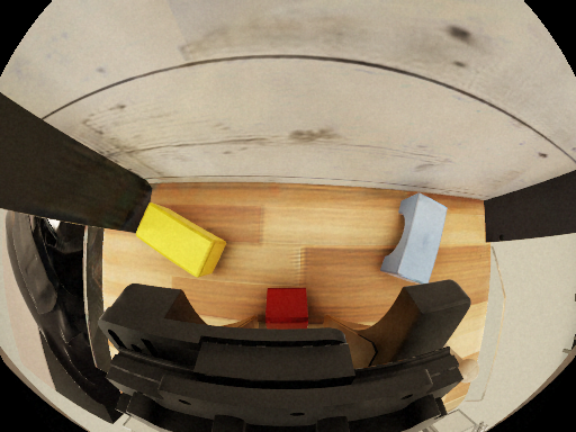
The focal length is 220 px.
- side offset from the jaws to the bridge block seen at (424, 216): Right by 9.4 cm.
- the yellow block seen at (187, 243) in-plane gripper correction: Left by 6.8 cm, up by 6.2 cm.
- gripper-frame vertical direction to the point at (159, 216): Up.
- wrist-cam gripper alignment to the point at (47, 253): Left by 35.6 cm, up by 0.8 cm.
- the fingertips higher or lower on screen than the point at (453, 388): Higher.
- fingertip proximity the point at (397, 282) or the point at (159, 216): The point at (397, 282).
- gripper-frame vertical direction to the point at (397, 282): Up.
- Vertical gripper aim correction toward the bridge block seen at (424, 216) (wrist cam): Up.
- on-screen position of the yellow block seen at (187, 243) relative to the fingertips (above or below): Above.
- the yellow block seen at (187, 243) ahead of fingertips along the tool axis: 0.7 cm.
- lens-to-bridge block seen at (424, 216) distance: 13.5 cm.
